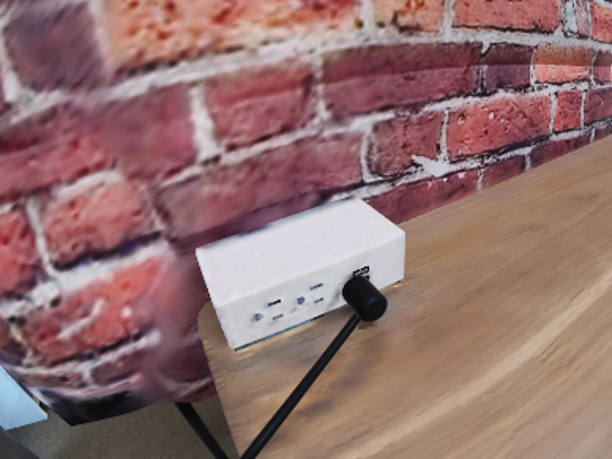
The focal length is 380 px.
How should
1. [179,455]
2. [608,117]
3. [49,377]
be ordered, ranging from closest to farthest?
[49,377], [608,117], [179,455]

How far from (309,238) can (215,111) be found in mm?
112

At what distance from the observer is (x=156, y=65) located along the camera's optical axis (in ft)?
0.692

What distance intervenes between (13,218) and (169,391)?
0.228m

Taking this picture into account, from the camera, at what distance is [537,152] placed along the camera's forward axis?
42.4 cm

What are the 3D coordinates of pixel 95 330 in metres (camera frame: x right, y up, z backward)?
(-0.166, -0.080, -0.258)

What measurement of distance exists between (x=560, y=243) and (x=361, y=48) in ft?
0.795

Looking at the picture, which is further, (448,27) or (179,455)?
(179,455)

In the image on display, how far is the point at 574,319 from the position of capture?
0.219 m

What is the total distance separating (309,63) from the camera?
0.263 m

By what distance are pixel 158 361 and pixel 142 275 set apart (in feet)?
0.295

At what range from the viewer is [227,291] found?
22.7 cm

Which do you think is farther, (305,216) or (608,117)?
(608,117)

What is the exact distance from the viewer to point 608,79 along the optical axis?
45.9 centimetres

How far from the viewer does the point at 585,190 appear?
0.357 metres

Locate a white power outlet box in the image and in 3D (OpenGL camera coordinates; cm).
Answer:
(251, 309), at (-3.4, -5.0, -23.0)

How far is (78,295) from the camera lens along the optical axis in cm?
24.4

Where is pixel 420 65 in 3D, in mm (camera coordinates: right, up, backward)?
(105, 148, -309)
